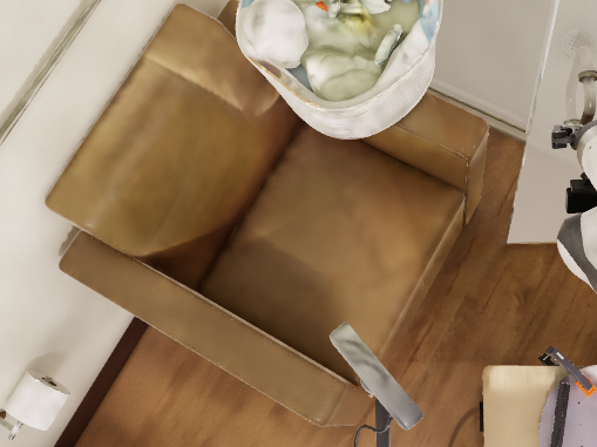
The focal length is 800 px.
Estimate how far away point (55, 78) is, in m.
1.59
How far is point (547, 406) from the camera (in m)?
1.55
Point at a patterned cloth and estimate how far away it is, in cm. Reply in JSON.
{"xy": [339, 27], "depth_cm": 157.2}
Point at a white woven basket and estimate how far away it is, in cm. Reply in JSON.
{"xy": [366, 123], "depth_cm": 170.2}
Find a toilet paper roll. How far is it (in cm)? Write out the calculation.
Position in the image: (34, 393)
Endpoints: (16, 387), (57, 413)
Apparent size = sqrt((57 - 16)^2 + (413 - 387)^2) = 49 px
True size: about 11.5 cm
Distance = focal length * true size / apparent size = 800 * 11.5 / 49 = 187.8 cm
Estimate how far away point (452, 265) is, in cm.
244.9
